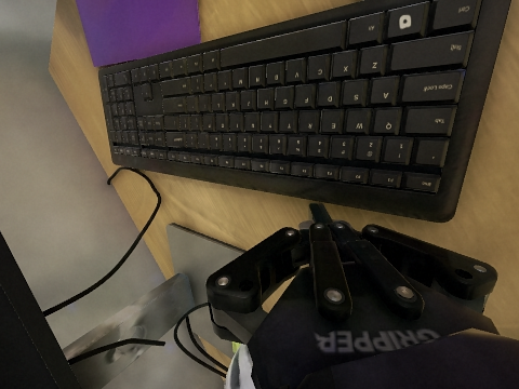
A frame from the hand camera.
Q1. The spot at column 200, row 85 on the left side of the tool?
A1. yes

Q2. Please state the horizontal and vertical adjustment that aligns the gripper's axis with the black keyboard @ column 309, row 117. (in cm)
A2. left 0.5cm / up 7.5cm

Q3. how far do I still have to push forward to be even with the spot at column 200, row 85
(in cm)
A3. 8.6cm

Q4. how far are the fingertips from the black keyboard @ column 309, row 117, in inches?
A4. 3.1in

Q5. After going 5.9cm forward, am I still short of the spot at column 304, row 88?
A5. no

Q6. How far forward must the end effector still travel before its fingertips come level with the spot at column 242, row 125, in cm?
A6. 5.5cm

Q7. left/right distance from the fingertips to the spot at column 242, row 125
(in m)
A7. left 0.063m

